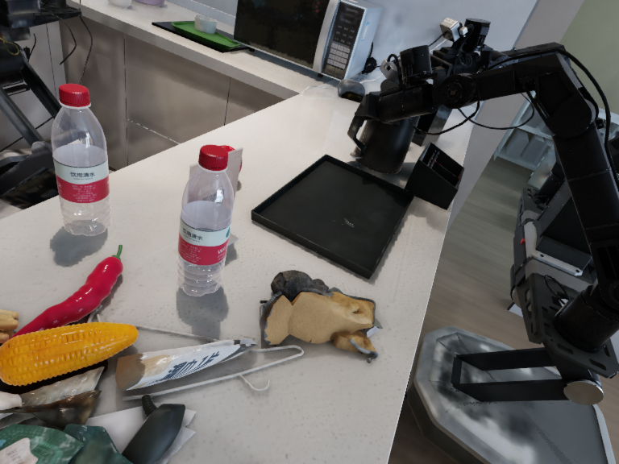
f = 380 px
Prompt: What is the direct line distance between the wrapped wet wipe at [189, 357] and the yellow toy corn cob at [107, 341], in cm?
Response: 8.3 centimetres

Prompt: What's the distance to point [205, 333] from the camera position, in cm?
Response: 47.3 centimetres

Prompt: Compute the depth of point [75, 244] in camera coordinates. [cm]
Response: 53.3 centimetres

Prompt: Compared to the yellow toy corn cob at [107, 341], how much farther from the lens is the black divided box at [429, 178], in cm?
Response: 49.9 centimetres

Prompt: Next, the distance between the black divided box at [429, 178] and the clear water bottle at [73, 170]. [cm]
Response: 71.3 centimetres

Prompt: am i right that point [519, 335] is further from camera than the wrapped wet wipe at [189, 357]
Response: Yes

